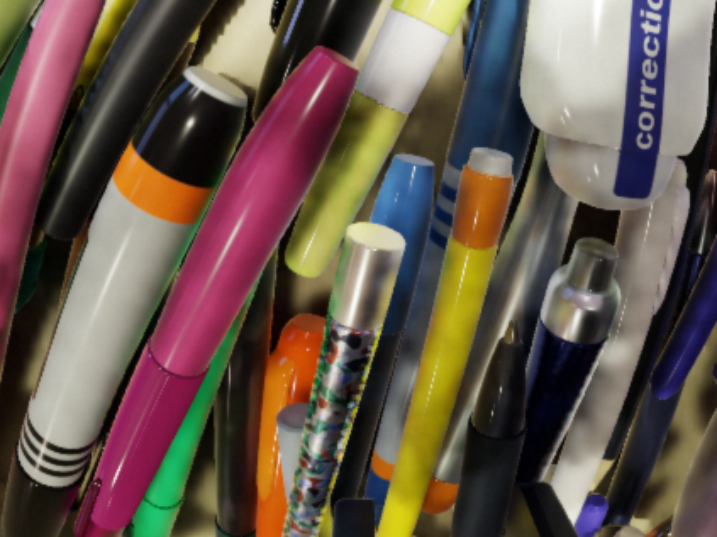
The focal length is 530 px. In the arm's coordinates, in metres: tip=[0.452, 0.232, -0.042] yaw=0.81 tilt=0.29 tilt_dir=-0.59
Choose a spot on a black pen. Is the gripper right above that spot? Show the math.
Black pen: at (472, 507)
Spot straight below the gripper: (430, 478)
Error right in the picture ≈ 0.007 m
Error up in the picture ≈ 0.000 m
Picture right, in the arm's axes = (cos(yaw), sin(yaw)) = (cos(0.81), sin(0.81)) = (0.689, 0.724)
Picture up, in the arm's axes = (-sin(yaw), cos(yaw)) = (-0.724, 0.689)
Move = error right × picture right + error up × picture up = 0.007 × (0.689, 0.724) + 0.000 × (-0.724, 0.689) = (0.005, 0.005) m
Goal = tip + move = (0.452, 0.232) + (0.005, 0.005) = (0.457, 0.237) m
Distance to move = √(0.005² + 0.005²) = 0.007 m
Lined up (within 0.02 m)? 0.007 < 0.02, so yes
